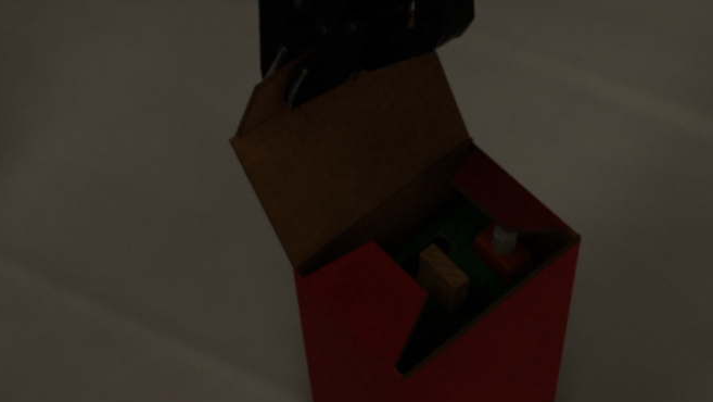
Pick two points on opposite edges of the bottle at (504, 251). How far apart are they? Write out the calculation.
Real span ~ 2.5 cm
Opposite edges: (483, 229), (525, 272)
Apparent span = sqrt((525 - 483)**2 + (272 - 229)**2) = 60 px
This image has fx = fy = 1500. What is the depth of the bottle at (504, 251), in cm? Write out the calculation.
Distance = focal length * real span / apparent span = 1500 * 2.5 / 60 = 62.5 cm
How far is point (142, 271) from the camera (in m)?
0.80
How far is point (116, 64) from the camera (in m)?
0.86
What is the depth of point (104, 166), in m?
0.83
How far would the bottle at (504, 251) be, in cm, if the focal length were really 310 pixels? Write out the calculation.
Distance = focal length * real span / apparent span = 310 * 2.5 / 60 = 12.9 cm
